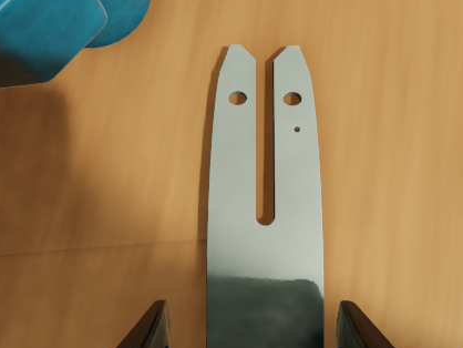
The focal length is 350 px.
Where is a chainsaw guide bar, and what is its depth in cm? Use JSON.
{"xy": [250, 267], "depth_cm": 11.8}
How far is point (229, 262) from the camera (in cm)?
11.8
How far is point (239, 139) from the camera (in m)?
0.126
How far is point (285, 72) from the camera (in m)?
0.131
